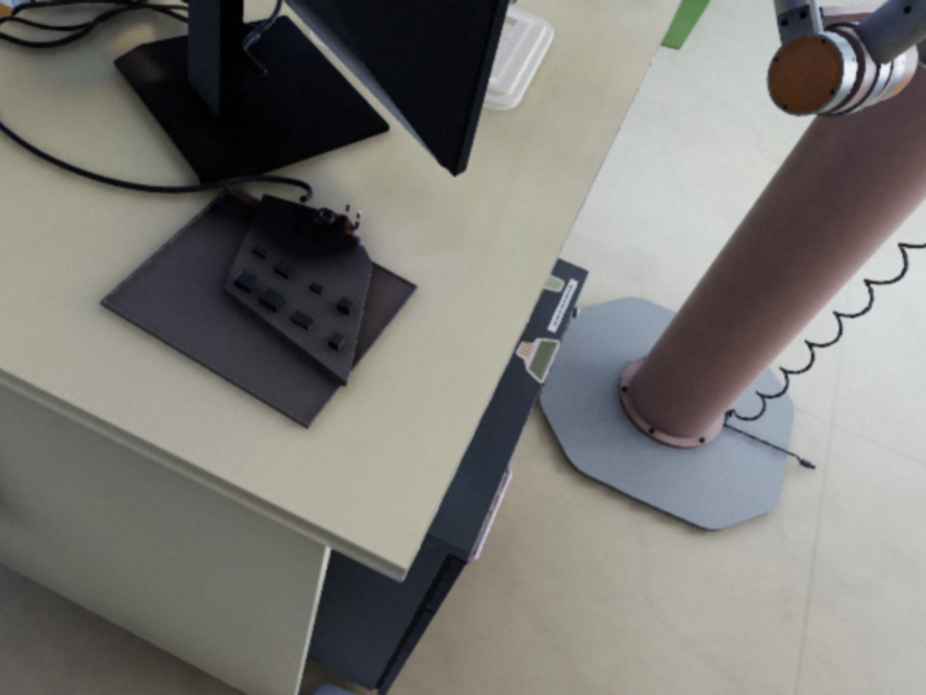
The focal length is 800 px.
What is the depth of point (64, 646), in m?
1.196
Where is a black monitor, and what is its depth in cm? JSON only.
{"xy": [270, 131], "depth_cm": 75.6}
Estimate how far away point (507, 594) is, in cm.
133.7
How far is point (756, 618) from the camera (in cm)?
137.6
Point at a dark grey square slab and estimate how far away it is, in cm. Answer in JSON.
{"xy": [174, 307], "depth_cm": 63.7}
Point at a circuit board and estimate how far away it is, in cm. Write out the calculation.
Pixel: (303, 275)
Edges: (237, 254), (362, 308)
Apparent size = sqrt((362 - 237)^2 + (308 - 254)^2) = 136 px
Actual size: about 11.4 cm
Depth = focal length * actual size / apparent size = 800 * 11.4 / 136 = 67.1 cm
